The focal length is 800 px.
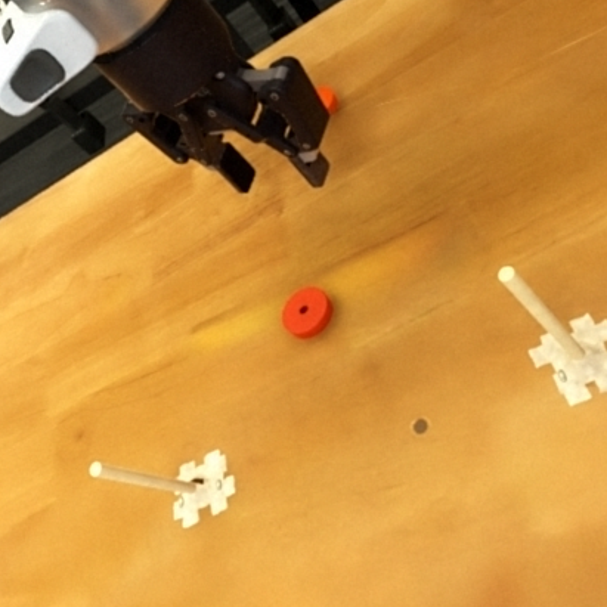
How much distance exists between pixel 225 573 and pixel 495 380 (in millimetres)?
196

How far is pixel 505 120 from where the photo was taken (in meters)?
0.55

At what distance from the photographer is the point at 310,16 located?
1.92 m

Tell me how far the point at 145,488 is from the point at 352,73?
0.37 metres

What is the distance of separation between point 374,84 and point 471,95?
0.10 m

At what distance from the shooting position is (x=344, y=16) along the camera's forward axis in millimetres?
718

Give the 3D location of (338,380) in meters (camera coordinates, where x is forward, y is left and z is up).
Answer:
(0.514, -0.022, -0.047)

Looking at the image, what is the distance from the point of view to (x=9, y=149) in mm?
933

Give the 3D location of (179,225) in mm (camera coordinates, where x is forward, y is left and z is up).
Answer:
(688, 108, 70)

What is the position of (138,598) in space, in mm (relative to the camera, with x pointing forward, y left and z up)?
(512, 103, -181)

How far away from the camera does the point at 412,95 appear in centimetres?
61.4

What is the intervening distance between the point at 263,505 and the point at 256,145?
32.4cm

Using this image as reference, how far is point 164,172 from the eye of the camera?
74.4cm

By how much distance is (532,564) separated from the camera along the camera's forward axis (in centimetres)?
39.6

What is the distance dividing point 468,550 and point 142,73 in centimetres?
31.0

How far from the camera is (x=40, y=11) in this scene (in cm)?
40.3

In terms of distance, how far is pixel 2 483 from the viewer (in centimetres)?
63.7
